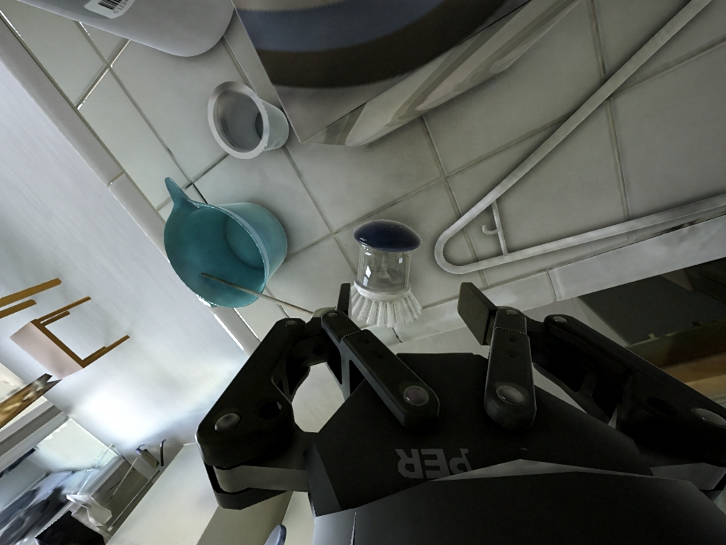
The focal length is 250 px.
In the wrist camera frame, the gripper points at the wooden stick at pixel (x=307, y=311) by going down.
Compared with the fingertips, the plastic clothes hanger at pixel (x=659, y=218) sits off to the side by 19.2 cm right.
The three-part move needed to put the fingertips on the blue container at pixel (x=196, y=233) is 18.5 cm left, 2.3 cm up and 8.2 cm forward.
To be level with the small white cup at pixel (x=230, y=115), the gripper must still advance 6.5 cm.
From the fingertips, the distance to pixel (x=220, y=275) comes to 19.4 cm.
The forward distance from the fingertips along the tool axis to the wooden stick at pixel (x=307, y=311) is 2.0 cm.
